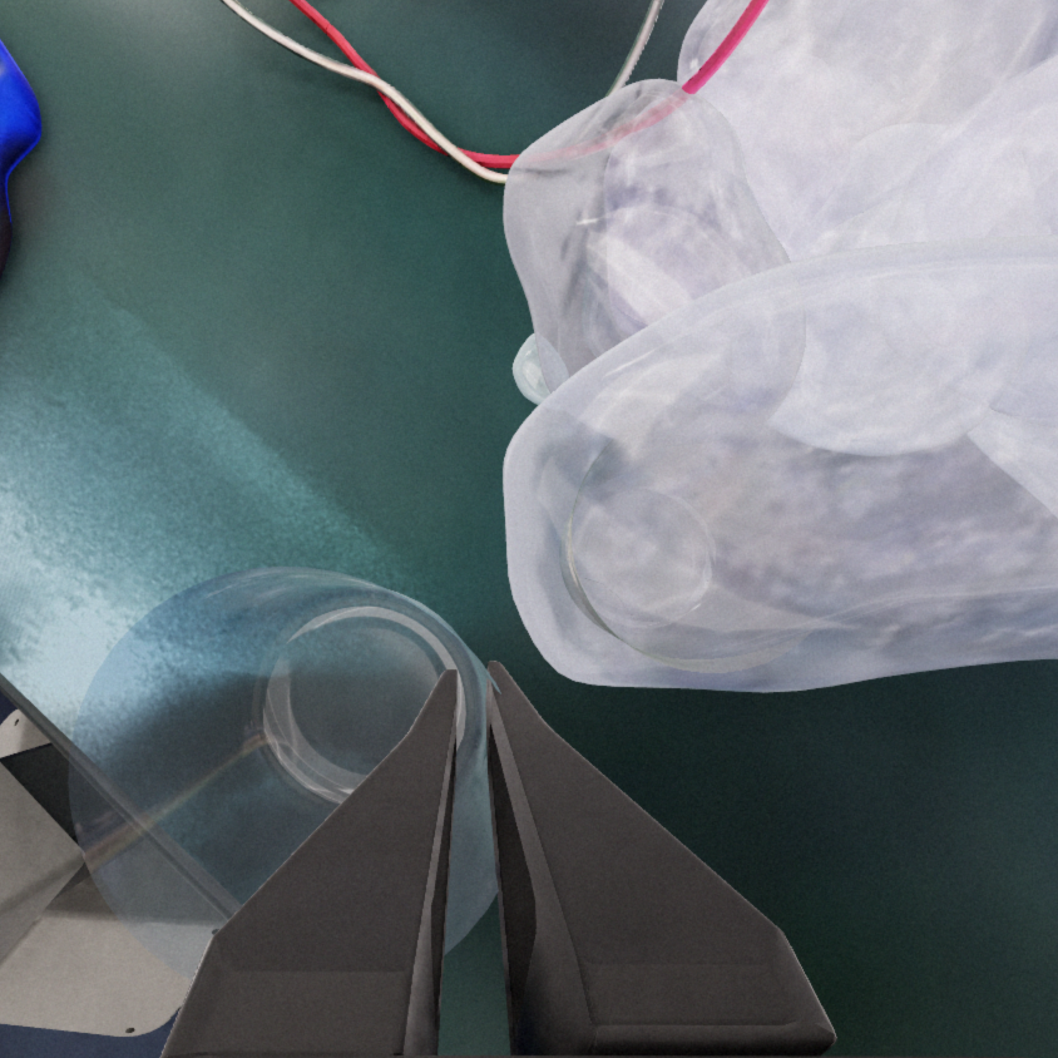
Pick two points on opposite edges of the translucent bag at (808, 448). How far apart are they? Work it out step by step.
Real size ≈ 13.9 cm
Edges: (798, 260), (822, 687)
Size in pixels = √((822 - 798)² + (687 - 260)²) = 428 px
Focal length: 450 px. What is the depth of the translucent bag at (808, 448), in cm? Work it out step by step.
Depth = focal length × real size / size in pixels = 450 × 13.9 / 428 = 14.6 cm
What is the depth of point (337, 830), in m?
0.055
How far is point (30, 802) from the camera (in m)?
0.403
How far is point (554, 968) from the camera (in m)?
0.045
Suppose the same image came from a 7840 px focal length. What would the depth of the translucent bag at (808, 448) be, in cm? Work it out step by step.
Depth = focal length × real size / size in pixels = 7840 × 13.9 / 428 = 254.6 cm
